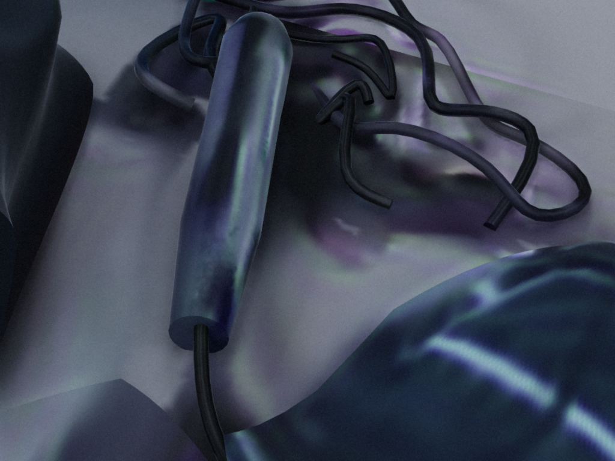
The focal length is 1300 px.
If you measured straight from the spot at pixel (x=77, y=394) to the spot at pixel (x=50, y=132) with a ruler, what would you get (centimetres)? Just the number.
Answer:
12.7
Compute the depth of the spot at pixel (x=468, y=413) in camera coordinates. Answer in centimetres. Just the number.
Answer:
49.5
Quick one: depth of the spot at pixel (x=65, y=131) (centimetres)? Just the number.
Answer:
58.3
